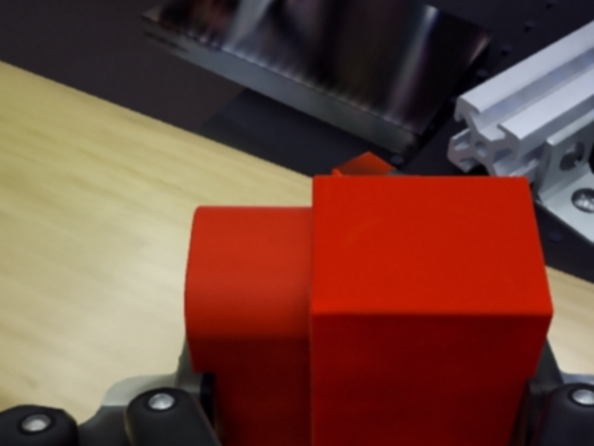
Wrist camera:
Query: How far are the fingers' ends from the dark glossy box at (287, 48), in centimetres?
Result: 33.5
